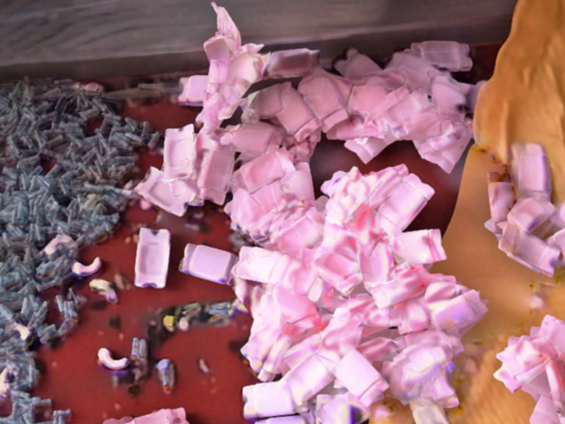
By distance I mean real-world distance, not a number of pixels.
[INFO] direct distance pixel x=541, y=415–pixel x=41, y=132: 238 millimeters
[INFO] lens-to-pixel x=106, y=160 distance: 765 millimeters
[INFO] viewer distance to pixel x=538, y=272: 731 millimeters
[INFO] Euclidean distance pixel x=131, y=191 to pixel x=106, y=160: 18 millimeters
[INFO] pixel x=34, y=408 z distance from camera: 725 millimeters
